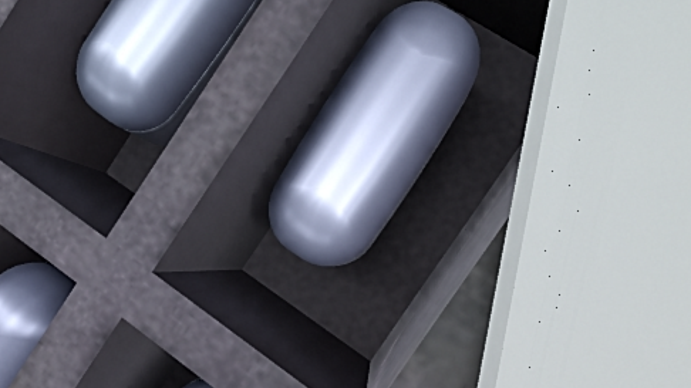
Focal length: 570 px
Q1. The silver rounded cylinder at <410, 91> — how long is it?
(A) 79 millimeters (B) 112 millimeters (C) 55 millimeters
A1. (C) 55 millimeters

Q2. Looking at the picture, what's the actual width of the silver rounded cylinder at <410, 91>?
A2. 24 millimeters

